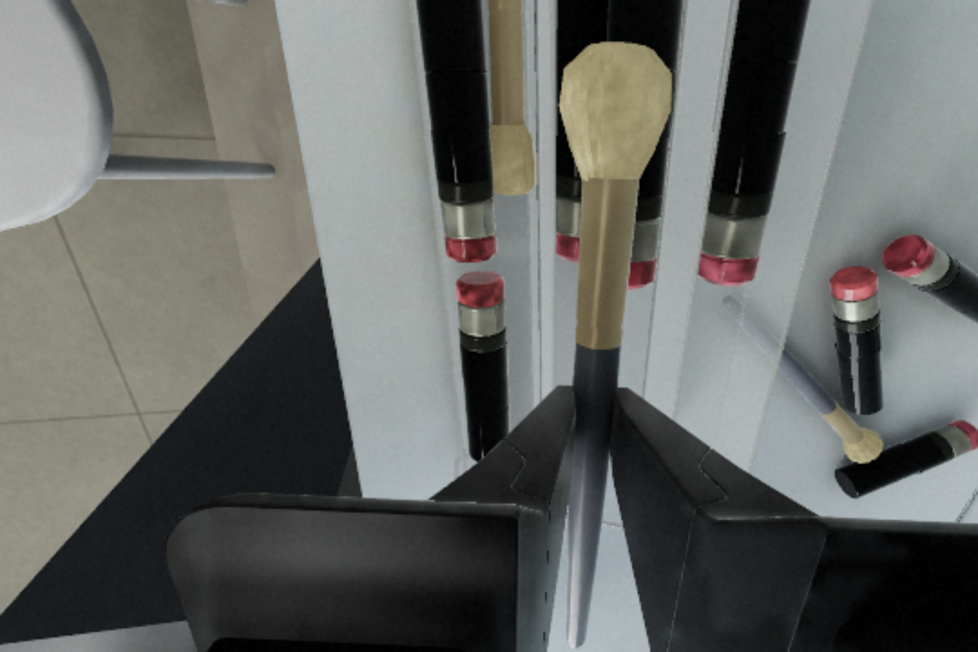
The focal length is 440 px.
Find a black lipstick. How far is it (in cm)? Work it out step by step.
Pixel: (455, 60)
Edge pixels: (424, 67), (485, 63)
Span in pixels = √((485 − 424)² + (67 − 63)²) = 61 px
Physical span ≈ 1.7 cm
Depth = focal length × physical span ÷ span in pixels = 440 × 1.7 ÷ 61 = 12.3 cm
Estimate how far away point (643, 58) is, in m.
0.074
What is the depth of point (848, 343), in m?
0.209
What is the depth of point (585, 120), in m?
0.076
